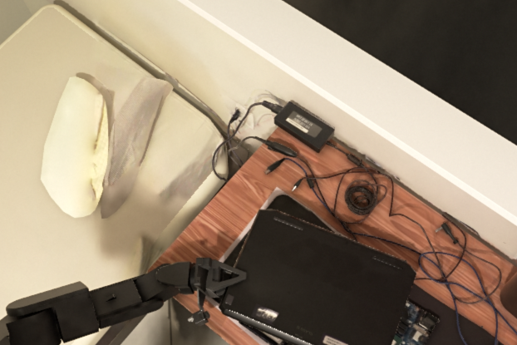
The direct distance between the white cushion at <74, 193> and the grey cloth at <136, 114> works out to 1 foot.
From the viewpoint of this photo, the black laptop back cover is 4 feet away.
